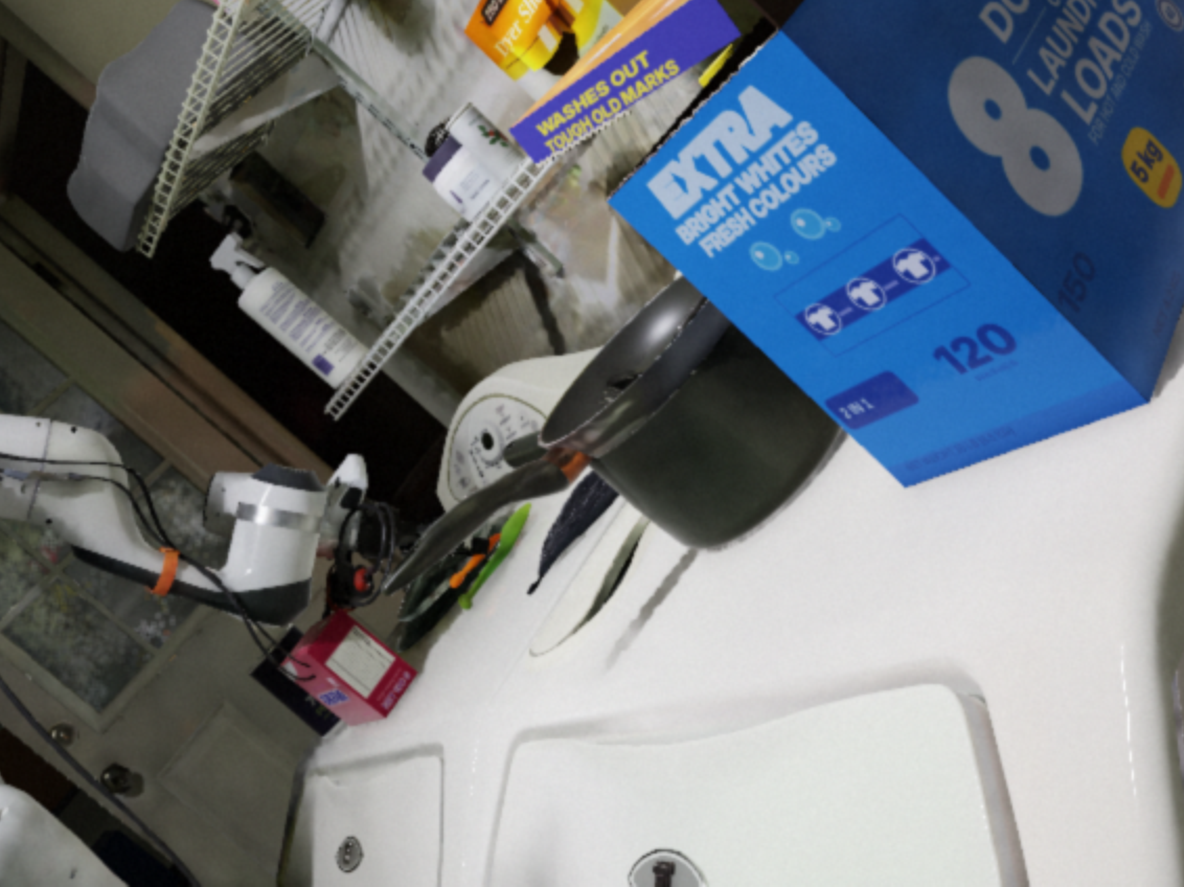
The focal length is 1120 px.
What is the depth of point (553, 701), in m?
0.884
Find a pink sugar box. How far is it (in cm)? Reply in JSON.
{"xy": [365, 695], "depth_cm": 130.2}
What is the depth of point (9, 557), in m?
2.543
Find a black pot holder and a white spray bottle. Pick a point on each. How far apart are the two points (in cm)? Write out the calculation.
Black pot holder: pixel (570, 521), depth ~ 121.5 cm
White spray bottle: pixel (300, 331), depth ~ 170.2 cm
Difference across the image ~ 46.2 cm
Depth difference = 170.2 - 121.5 = 48.7 cm
Straight-line distance = sqrt(difference across the image**2 + depth difference**2) = sqrt(46.2**2 + 48.7**2) = 67.1 cm
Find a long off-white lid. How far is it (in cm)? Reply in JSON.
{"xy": [574, 618], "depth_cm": 94.9}
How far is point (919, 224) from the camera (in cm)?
51.1
